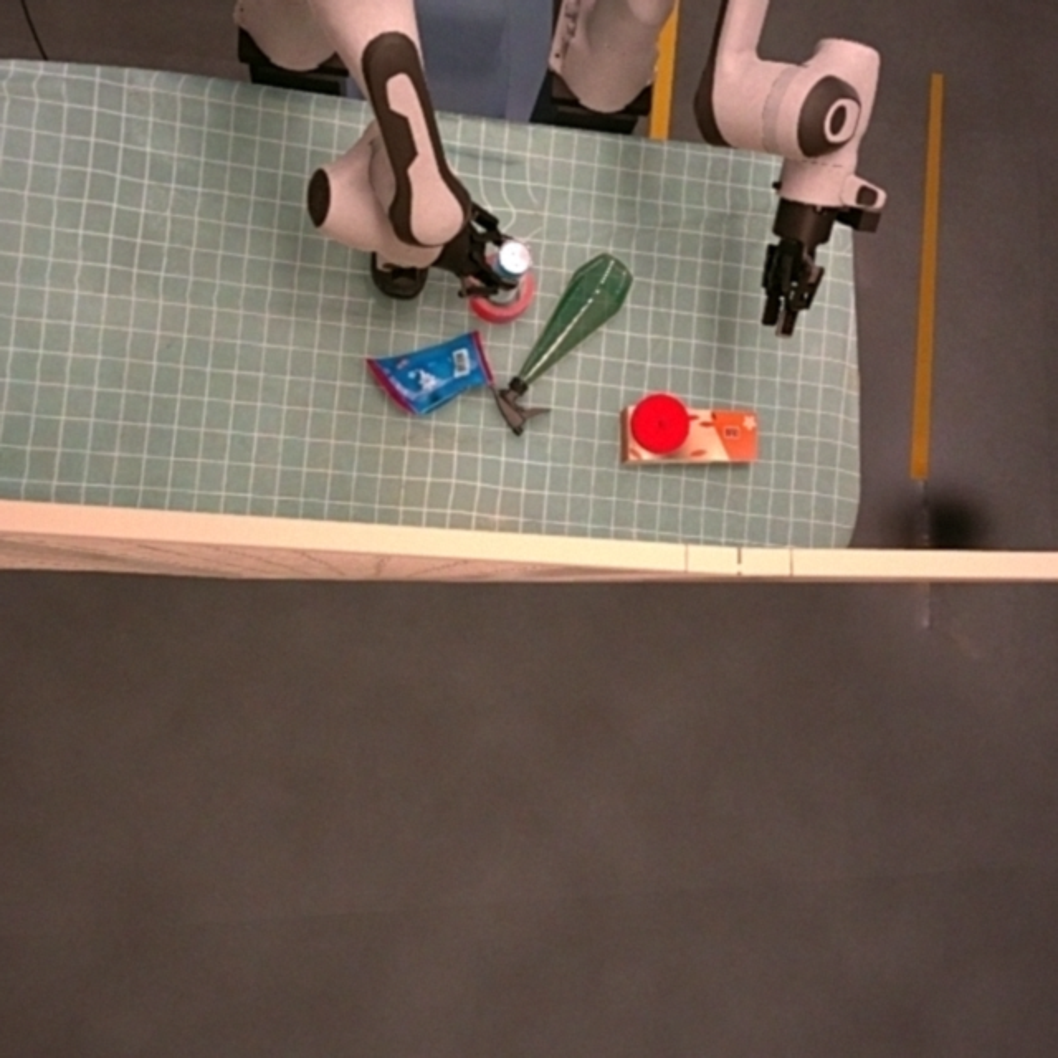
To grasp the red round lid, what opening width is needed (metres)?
Around 0.09 m, I'd say.
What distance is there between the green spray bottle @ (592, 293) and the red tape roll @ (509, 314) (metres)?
It comes to 0.13 m.
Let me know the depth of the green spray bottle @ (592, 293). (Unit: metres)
Estimated at 1.40 m.
